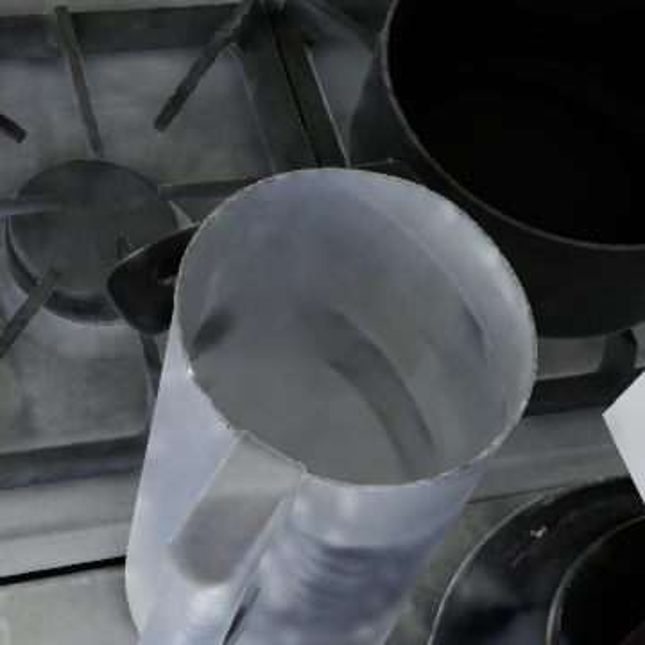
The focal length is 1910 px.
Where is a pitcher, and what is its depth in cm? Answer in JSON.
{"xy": [328, 359], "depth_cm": 77.5}
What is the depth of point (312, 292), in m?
0.741
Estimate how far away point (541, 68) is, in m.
0.974
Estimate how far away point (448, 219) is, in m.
0.687
